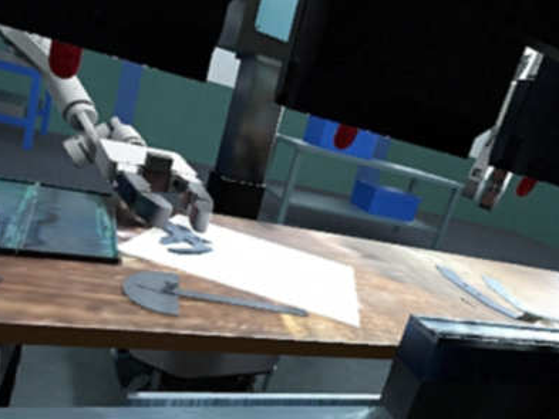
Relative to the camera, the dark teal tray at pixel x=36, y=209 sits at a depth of 547 mm.
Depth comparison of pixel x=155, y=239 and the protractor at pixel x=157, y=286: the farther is pixel x=155, y=239.
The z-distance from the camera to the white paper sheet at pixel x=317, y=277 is 599 mm.
